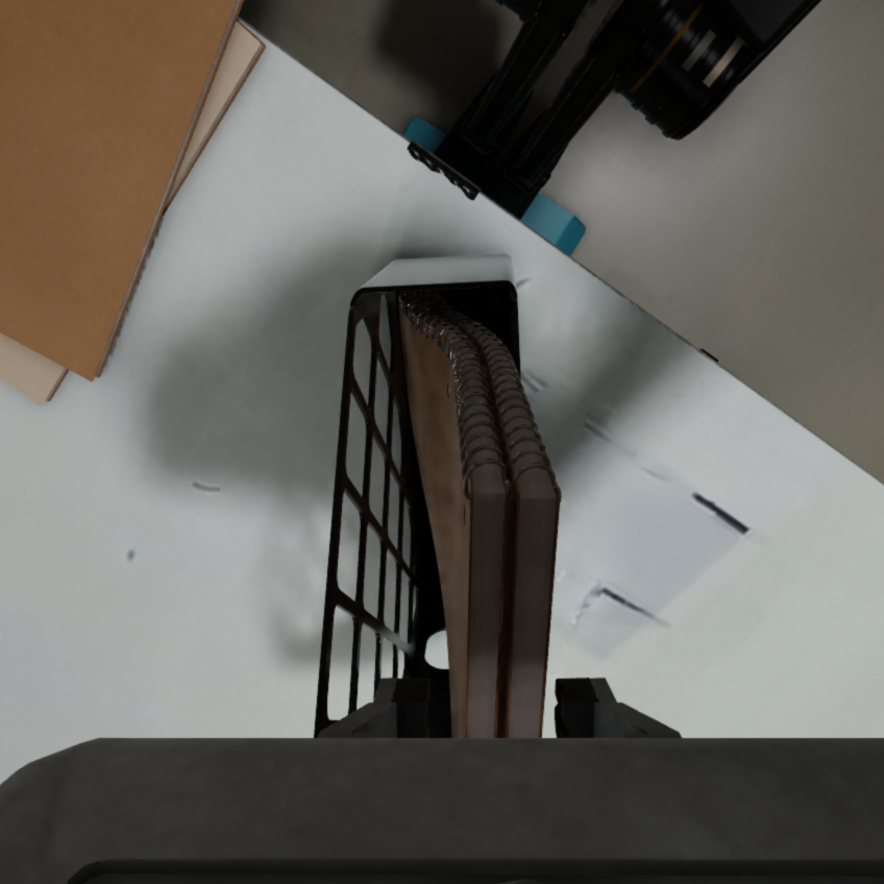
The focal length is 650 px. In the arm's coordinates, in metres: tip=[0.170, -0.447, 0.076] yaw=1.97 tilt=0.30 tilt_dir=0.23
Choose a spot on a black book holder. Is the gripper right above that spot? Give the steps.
Black book holder: pixel (476, 293)
Going straight down, the gripper lands at: (492, 640)
Gap right in the image ≈ -0.012 m
Gap up in the image ≈ 0.077 m
Image right, in the arm's axes = (cos(yaw), sin(yaw)) = (cos(1.97), sin(1.97)) = (-0.389, 0.921)
Image up, in the arm's axes = (-sin(yaw), cos(yaw)) = (-0.921, -0.389)
Move = gap right × image right + gap up × image up = -0.012 × (-0.389, 0.921) + 0.077 × (-0.921, -0.389) = (-0.066, -0.041) m
Target = tip + move = (0.170, -0.447) + (-0.066, -0.041) = (0.104, -0.488) m
Distance to move = √((-0.066)² + (-0.041)²) = 0.078 m
Lined up (within 0.02 m)? 0.078 ≥ 0.02, so no
